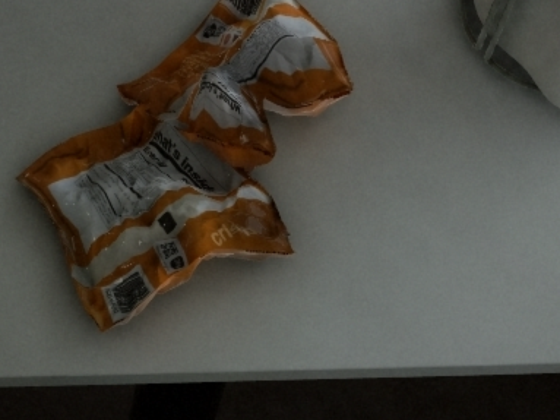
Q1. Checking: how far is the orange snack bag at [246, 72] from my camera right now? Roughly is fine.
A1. In camera coordinates, the orange snack bag at [246, 72] has a depth of 165 cm.

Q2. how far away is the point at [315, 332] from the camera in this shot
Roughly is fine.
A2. The range from the camera to the point at [315, 332] is 164 cm.

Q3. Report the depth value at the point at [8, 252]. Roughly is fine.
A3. The estimated depth of the point at [8, 252] from the camera is 163 cm.

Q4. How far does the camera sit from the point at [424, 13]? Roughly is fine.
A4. The distance from the camera to the point at [424, 13] is 176 cm.

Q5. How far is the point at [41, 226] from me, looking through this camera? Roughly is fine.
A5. Along the camera's viewing axis, the point at [41, 226] is 164 cm out.

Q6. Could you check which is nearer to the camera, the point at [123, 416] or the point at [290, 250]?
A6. Of the point at [290, 250] and the point at [123, 416], the one nearer the lens is the point at [290, 250].

